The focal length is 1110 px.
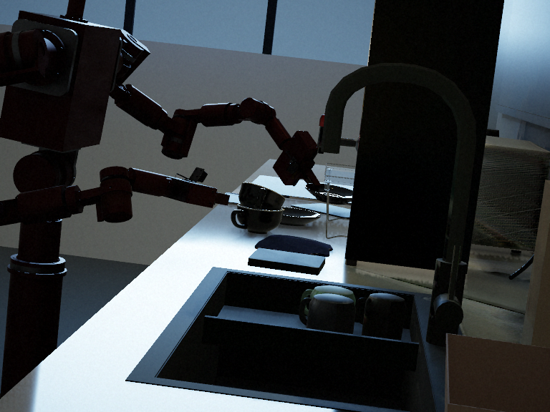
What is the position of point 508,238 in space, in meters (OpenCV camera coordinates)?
(0.551, 0.077, 2.633)

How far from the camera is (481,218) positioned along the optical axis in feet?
8.638

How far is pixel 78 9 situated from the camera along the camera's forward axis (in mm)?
2678

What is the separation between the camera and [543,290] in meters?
1.598

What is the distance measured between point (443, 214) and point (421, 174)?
9.3 centimetres

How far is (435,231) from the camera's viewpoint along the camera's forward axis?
222.5 cm

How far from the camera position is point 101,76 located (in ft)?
9.031

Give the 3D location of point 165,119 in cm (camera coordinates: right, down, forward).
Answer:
(-31.8, -25.3, 324.3)

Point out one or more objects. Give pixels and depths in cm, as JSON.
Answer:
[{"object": "clear plastic shelf", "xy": [331, 177], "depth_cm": 252.8}, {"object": "black saucer", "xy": [299, 215], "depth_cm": 277.2}, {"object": "cup", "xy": [255, 192], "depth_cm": 248.3}, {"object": "black rectangular slab", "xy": [314, 267], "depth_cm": 211.2}]

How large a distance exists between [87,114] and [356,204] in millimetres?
817

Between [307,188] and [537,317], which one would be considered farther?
[307,188]

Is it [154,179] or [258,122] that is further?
[258,122]

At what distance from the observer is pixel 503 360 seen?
1.274 m

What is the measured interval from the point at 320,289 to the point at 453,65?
55.2 centimetres

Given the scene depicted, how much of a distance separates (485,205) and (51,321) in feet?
3.609

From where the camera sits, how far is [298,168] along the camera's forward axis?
3.081 m

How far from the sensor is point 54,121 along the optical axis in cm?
258.8

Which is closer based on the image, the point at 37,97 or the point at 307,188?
the point at 37,97
